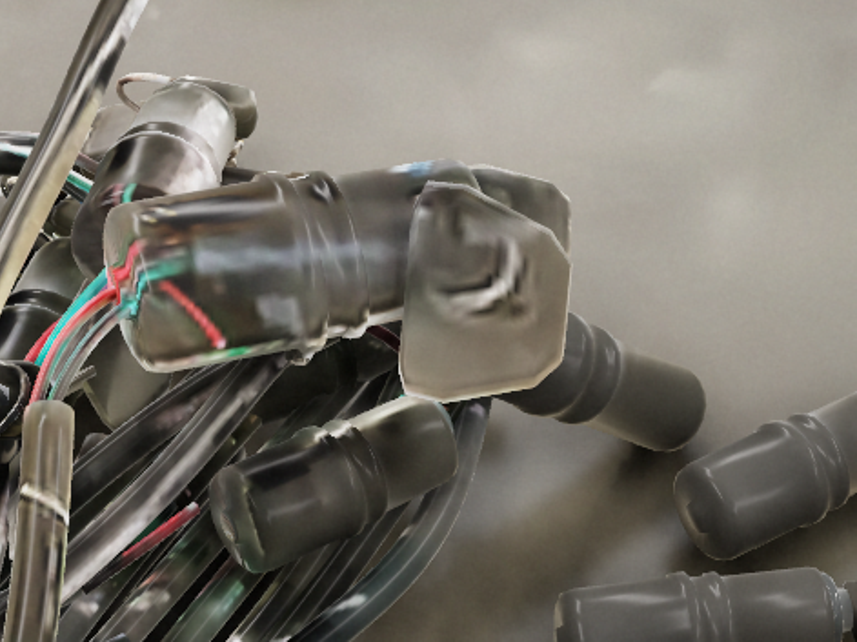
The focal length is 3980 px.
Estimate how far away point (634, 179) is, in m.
0.93
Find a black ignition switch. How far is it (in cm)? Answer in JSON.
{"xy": [439, 273], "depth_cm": 77.5}
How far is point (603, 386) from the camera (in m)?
0.84
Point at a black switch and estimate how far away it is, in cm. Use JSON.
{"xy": [62, 139], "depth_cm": 77.4}
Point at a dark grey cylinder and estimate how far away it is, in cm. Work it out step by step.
Pixel: (357, 451)
Endpoints: (219, 536), (451, 422)
Size in the image = sqrt((451 - 219)^2 + (536 - 422)^2) = 258 px
Physical size ≈ 5.3 cm
Distance = focal length * physical size / size in the image = 3980 * 5.3 / 258 = 81.8 cm
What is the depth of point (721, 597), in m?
0.81
